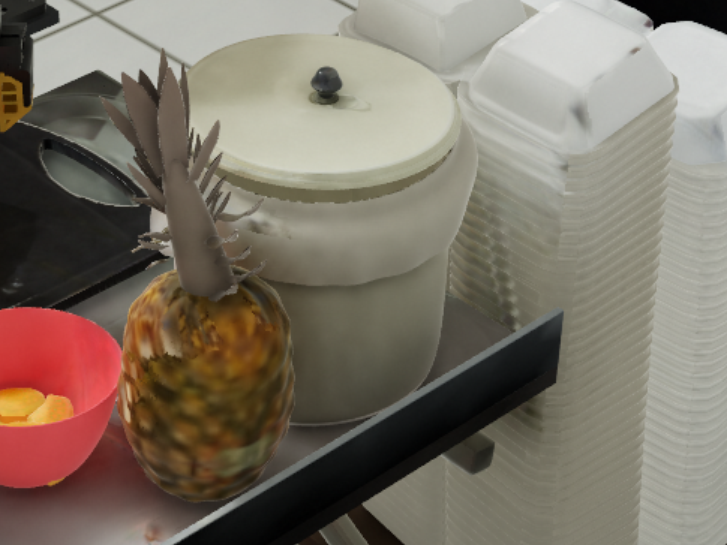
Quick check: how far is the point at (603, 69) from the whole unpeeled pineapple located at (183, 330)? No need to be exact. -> Approximately 0.4 metres
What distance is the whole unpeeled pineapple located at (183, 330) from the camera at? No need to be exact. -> Approximately 1.6 metres
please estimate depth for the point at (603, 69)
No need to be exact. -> Approximately 1.8 metres
